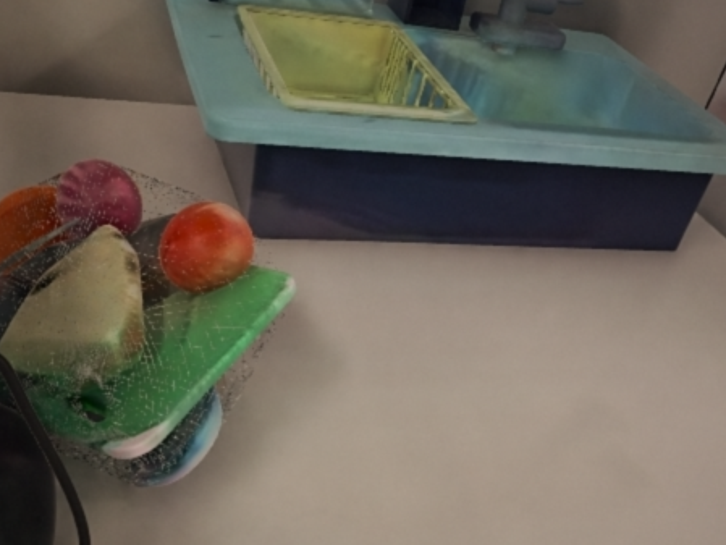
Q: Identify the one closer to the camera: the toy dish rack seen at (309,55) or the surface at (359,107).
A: the surface at (359,107)
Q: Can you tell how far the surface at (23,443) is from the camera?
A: about 35.8 centimeters
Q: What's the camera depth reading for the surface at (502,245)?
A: about 67.1 centimeters
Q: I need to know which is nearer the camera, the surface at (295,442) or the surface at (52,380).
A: the surface at (52,380)
